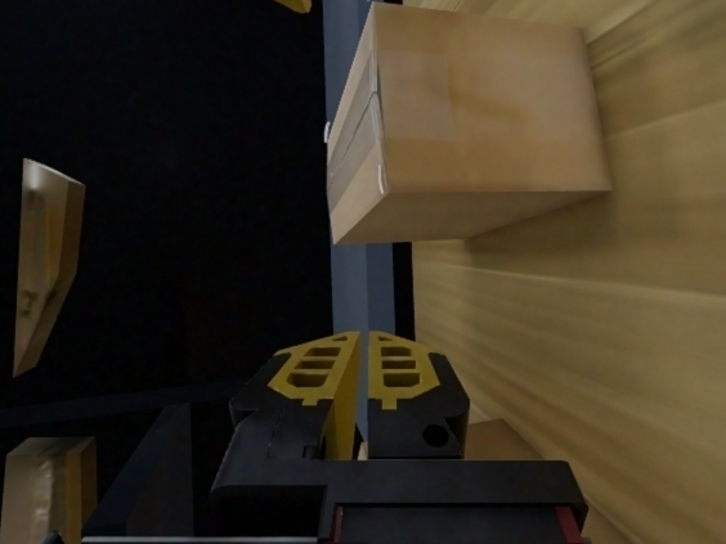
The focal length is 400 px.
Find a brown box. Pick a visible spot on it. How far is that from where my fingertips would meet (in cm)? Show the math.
Where the fingertips would meet: pixel (364, 346), depth ~ 16.5 cm
Brown box: pixel (500, 102), depth ~ 21.4 cm
Ahead = object depth - fingertip depth = 21.4 - 16.5 = 4.9 cm
Right of the fingertips ~ 6.8 cm
Down from the fingertips ~ -11.4 cm
Total distance = sqrt(ahead**2 + right**2 + down**2) = sqrt(4.9**2 + 6.8**2 + (-11.4)**2) = 14.1 cm
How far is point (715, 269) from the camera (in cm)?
17.2
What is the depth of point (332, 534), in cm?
6.8
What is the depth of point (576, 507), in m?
0.07
